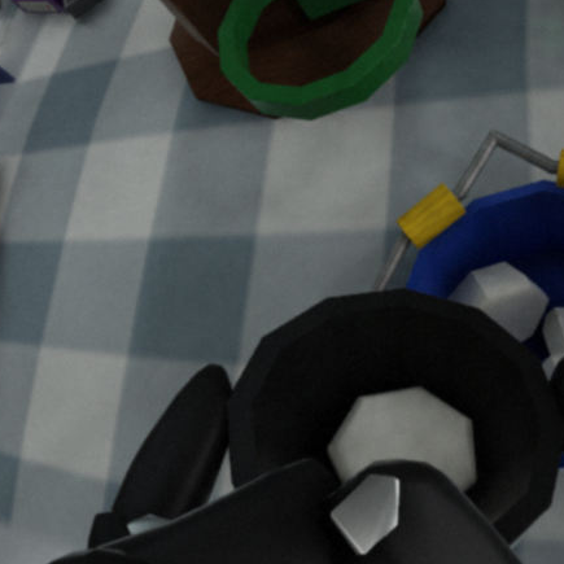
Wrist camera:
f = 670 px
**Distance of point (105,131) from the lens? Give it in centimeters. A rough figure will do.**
33 centimeters

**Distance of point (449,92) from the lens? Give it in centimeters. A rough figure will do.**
25 centimeters

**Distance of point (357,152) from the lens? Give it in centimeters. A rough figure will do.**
26 centimeters

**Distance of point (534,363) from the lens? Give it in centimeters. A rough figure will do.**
13 centimeters

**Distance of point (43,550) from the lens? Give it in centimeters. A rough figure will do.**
27 centimeters

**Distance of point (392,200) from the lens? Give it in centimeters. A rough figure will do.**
25 centimeters

